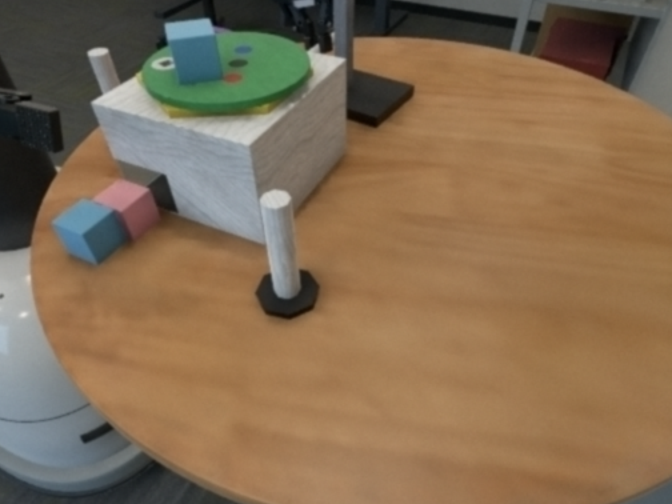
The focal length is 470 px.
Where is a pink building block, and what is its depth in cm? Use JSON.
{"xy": [142, 203], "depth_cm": 34.8}
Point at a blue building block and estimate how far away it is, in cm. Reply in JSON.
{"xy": [88, 235], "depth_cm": 32.2}
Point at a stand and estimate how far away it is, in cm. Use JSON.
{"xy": [362, 92], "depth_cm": 48.9}
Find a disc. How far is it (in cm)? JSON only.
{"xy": [270, 79], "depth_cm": 32.4}
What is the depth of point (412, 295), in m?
0.318
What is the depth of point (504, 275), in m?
0.330
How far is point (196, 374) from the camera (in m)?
0.278
